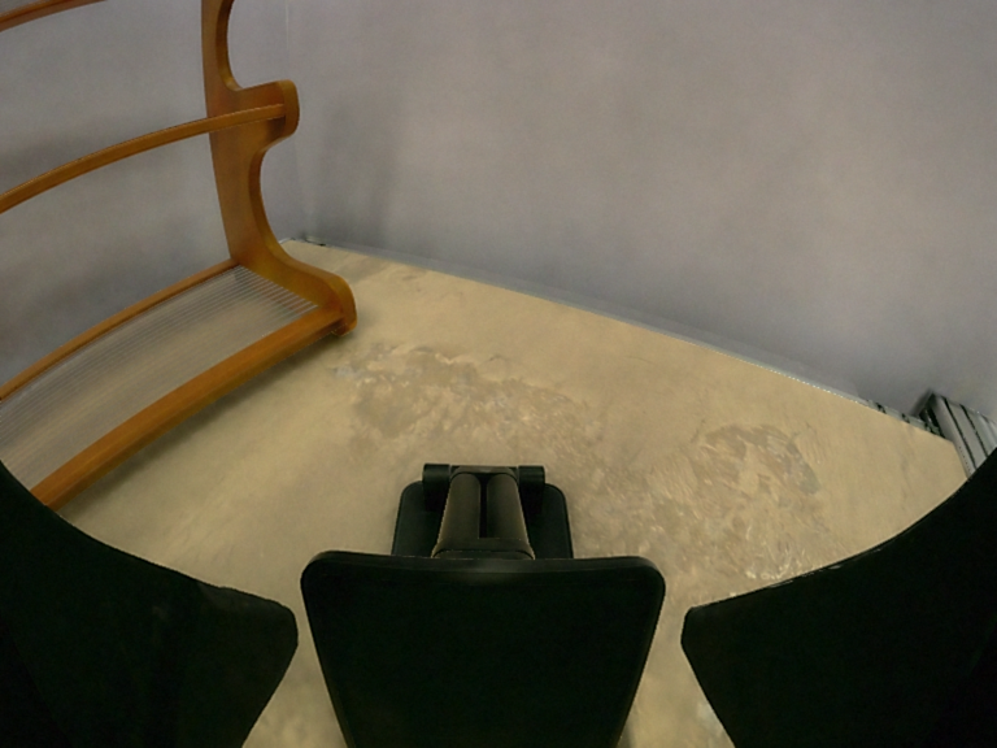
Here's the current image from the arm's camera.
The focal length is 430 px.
If I want the fingers aimed exactly at the brown wooden shelf rack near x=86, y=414, how do I shift them without going forward, in millimetres? Leave out the unit. Count right and up as positive.
=> (-250, +14)
Tool tip moves 100 mm along its heading. Still short of point x=500, y=153 afterwards? Write 1 for yes and 0 for no.
=> 1
what sideways move puts the gripper in line with point x=789, y=65, in millimetres? Leave out the unit. Positive means right.
=> +214
Give the lateral move that would center the gripper on point x=500, y=153. Use millimetres. Leave out the unit. Use signs: + is right.
=> +4
Given the gripper's current pointing direction, how far ahead of the fingertips is the brown wooden shelf rack, in millimetres? Leave out the unit.
=> 97
How should I move, left or right, to get my gripper in line with point x=718, y=231?
=> right
how far is point x=718, y=231 in front of gripper along the direction its pointing
Use millimetres. Leave out the unit.
=> 243
